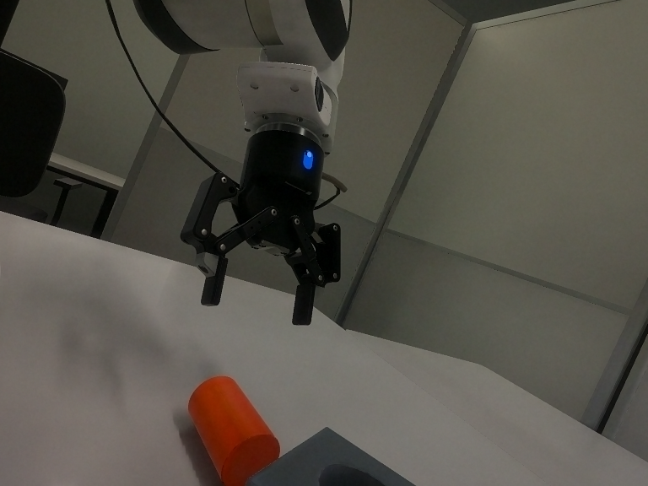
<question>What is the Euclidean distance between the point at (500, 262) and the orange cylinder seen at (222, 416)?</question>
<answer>Looks like 1.24 m.</answer>
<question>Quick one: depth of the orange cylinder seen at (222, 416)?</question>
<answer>It's roughly 0.31 m from the lens.</answer>
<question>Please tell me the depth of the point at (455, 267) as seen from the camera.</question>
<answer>Estimated at 1.48 m.</answer>
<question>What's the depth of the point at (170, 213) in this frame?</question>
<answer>Somewhere near 1.50 m.</answer>
